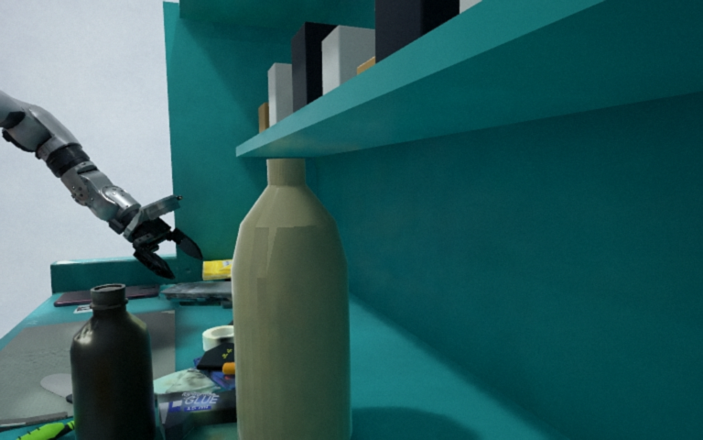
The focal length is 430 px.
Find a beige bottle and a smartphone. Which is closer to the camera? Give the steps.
Beige bottle: pixel (297, 324), depth ≈ 31.1 cm
Smartphone: pixel (80, 299), depth ≈ 78.2 cm
Depths: 31.1 < 78.2
Closer to the camera: beige bottle
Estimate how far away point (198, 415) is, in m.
0.386
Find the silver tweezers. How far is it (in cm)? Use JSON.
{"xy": [19, 423], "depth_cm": 36.5}
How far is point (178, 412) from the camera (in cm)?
38.5
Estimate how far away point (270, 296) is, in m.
0.308
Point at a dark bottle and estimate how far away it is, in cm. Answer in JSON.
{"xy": [98, 389], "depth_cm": 32.8}
